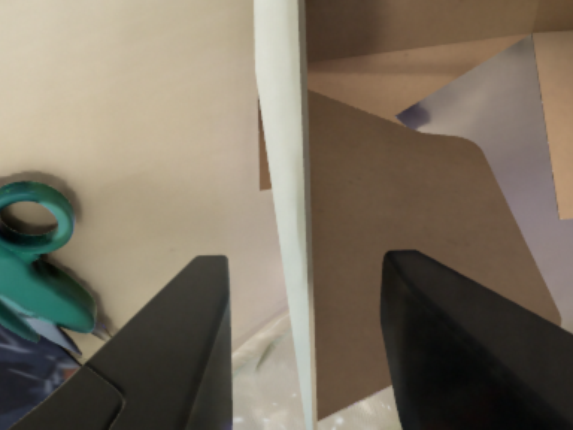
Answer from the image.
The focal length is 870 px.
### whats closer to the camera pixel x=376, y=302 or the green thread snips at x=41, y=305
The nearer one is pixel x=376, y=302.

### What is the distance between the camera and pixel x=47, y=393 in millimetres?
384 mm from the camera.

### Camera distance of pixel x=406, y=348 in millimetres?
98 mm from the camera.

### How far apart are the green thread snips at x=41, y=305 and pixel x=105, y=393 in real space, point to point in millimetres?
I get 265 mm.

### How far off is pixel x=105, y=393 from whoever took this picture in millimetres?
Looks like 69 mm.

### Looking at this photo, what's the depth of pixel x=485, y=41 in millimetres?
Roughly 249 mm.

